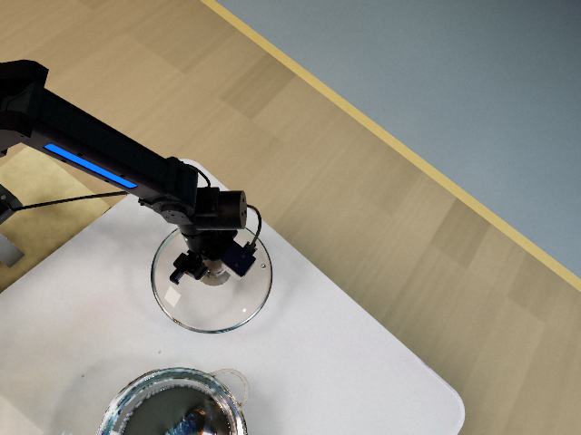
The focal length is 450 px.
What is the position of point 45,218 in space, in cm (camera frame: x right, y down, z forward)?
(-54.5, 0.3, 101.0)

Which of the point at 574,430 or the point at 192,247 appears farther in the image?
the point at 574,430

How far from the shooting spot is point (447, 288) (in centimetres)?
189.5

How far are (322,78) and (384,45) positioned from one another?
44.6 cm

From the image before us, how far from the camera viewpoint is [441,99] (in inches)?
92.16

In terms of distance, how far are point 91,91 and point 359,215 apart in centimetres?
131.1

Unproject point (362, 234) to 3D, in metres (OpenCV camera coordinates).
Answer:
(0.309, 0.072, 1.938)

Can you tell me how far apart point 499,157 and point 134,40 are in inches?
73.53

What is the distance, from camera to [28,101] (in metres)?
0.45

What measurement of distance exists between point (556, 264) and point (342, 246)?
0.99m

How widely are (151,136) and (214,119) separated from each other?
29.2cm

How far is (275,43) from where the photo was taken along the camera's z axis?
2314mm

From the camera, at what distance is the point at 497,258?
1996mm

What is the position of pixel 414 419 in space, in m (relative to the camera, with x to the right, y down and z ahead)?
(0.257, 0.418, 0.939)

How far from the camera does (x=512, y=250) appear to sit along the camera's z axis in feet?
6.65

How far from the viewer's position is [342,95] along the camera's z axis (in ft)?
7.36

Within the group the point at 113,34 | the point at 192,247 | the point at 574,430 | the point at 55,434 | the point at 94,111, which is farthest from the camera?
the point at 113,34

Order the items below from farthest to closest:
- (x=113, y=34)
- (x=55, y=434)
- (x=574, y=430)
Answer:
(x=113, y=34) → (x=574, y=430) → (x=55, y=434)

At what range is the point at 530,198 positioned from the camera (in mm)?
2165

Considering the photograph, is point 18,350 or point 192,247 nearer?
point 192,247

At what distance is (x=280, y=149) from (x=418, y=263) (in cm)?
78.3

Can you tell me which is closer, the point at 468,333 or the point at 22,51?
the point at 468,333

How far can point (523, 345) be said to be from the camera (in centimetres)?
184.3
